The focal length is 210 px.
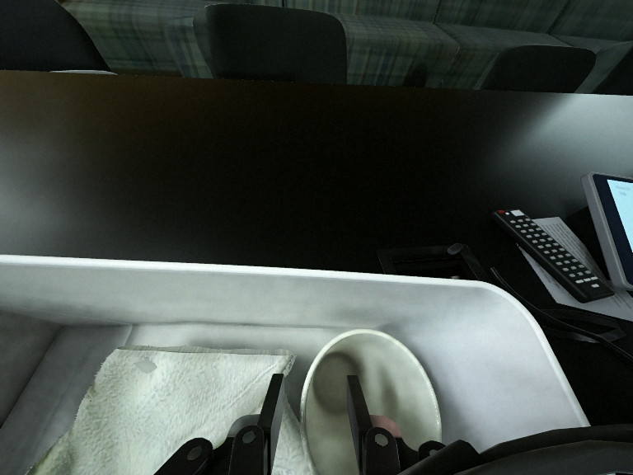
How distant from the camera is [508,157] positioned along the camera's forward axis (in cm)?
48.0

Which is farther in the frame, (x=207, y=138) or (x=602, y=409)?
(x=207, y=138)

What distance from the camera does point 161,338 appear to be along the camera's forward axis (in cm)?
22.6

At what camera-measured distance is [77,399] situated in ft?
0.63

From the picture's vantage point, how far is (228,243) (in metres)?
0.29

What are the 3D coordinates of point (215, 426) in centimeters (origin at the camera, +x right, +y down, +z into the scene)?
(-7.2, 13.4, 14.8)

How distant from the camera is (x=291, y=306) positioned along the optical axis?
153 mm

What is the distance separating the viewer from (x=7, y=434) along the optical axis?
0.18 metres

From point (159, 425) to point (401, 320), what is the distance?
0.20 meters

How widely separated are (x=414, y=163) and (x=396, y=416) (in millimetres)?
422

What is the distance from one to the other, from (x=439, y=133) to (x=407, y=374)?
0.55 m

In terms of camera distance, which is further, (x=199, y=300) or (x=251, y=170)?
(x=251, y=170)

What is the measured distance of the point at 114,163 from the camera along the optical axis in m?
0.35

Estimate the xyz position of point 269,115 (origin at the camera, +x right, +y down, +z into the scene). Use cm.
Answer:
(-10.5, -27.2, 46.6)

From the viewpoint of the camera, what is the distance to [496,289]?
10.9 centimetres

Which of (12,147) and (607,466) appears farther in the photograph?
(12,147)

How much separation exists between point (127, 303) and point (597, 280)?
56.6cm
